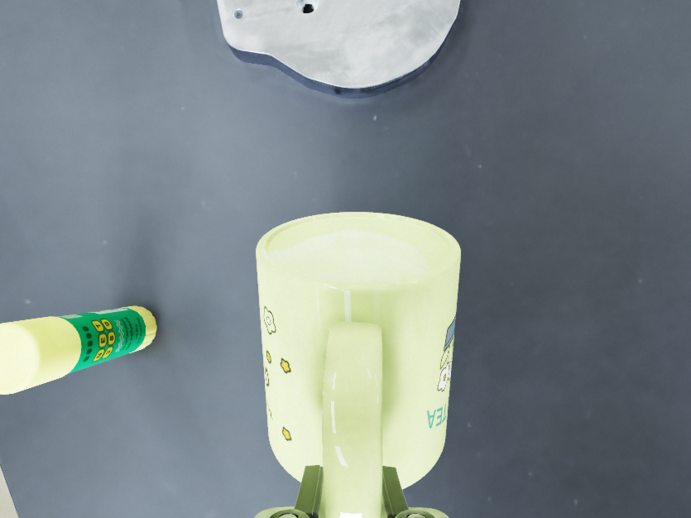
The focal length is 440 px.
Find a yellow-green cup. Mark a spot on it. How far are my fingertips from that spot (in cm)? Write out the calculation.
Where the fingertips would meet: at (350, 494), depth ≈ 15.9 cm
Yellow-green cup: at (368, 385), depth ≈ 12.9 cm
Ahead = object depth - fingertip depth = 12.9 - 15.9 = -3.0 cm
Right of the fingertips ≈ 0.5 cm
Down from the fingertips ≈ -4.9 cm
Total distance = √(ahead² + right² + down²) = √((-3.0)² + 0.5² + (-4.9)²) = 5.8 cm
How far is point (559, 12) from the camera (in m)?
0.314
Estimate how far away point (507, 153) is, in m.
0.307
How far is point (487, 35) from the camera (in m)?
0.313
